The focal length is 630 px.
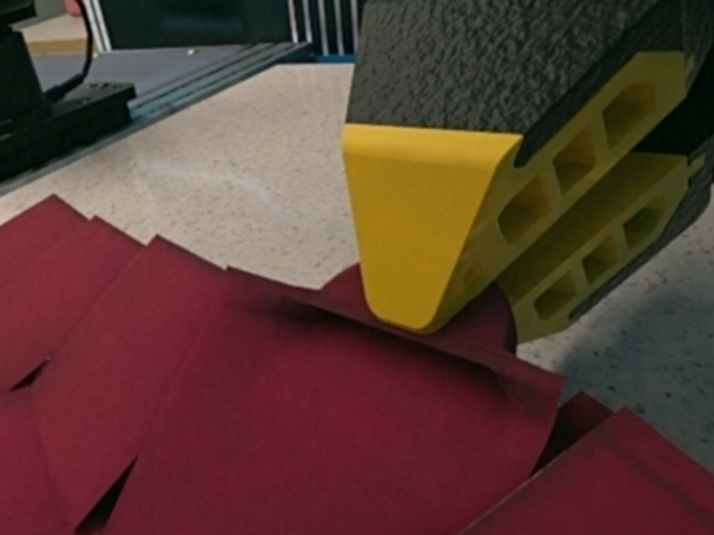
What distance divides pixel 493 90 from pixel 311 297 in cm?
5.6

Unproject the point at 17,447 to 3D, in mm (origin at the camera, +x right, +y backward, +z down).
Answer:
(-106, -173, 56)

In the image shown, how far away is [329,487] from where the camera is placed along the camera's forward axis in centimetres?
12.4

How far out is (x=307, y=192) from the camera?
33.7 centimetres

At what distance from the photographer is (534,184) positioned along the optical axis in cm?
12.6

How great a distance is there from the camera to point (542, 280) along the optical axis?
14.3 cm

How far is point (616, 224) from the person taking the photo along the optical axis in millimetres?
148

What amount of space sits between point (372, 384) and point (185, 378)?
1.88 inches

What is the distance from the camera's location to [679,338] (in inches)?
8.31

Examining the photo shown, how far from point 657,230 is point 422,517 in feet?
0.279

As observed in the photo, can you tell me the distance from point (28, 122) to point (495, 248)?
41.4 cm

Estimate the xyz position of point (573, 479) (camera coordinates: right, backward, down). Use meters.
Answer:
(0.033, -0.110, 0.035)

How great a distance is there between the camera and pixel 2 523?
147 millimetres

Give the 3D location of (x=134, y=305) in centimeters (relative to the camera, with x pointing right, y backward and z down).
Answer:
(-7.4, -19.7, 1.3)

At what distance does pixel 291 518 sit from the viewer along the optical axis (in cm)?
12.3

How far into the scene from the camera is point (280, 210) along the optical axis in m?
0.321
